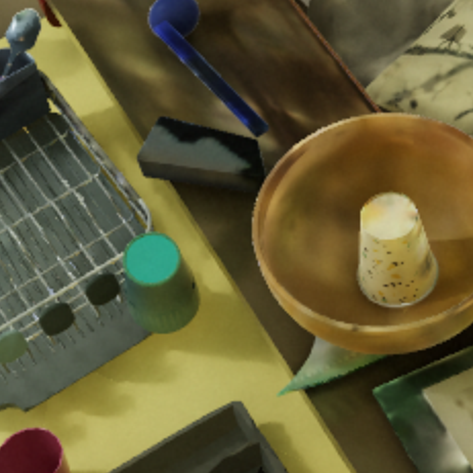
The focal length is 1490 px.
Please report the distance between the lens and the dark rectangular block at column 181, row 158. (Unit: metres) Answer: 1.72
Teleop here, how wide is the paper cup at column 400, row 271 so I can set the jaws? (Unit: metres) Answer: 0.07
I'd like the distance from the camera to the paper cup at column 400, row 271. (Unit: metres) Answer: 1.57
